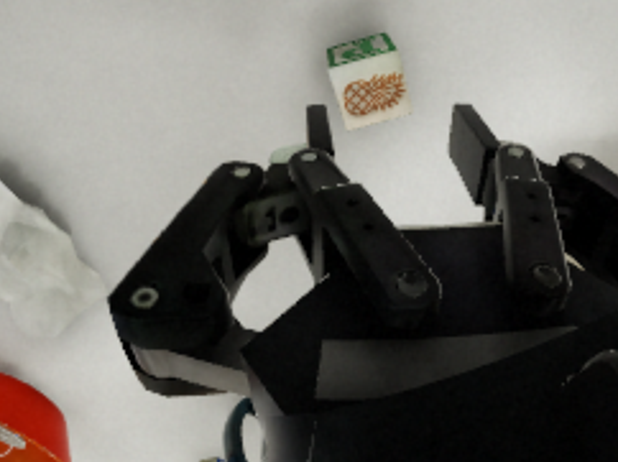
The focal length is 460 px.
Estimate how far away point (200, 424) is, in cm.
38.2
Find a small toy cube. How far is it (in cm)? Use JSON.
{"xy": [366, 70], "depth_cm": 17.9}
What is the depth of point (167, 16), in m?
0.20
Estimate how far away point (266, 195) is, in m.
0.12
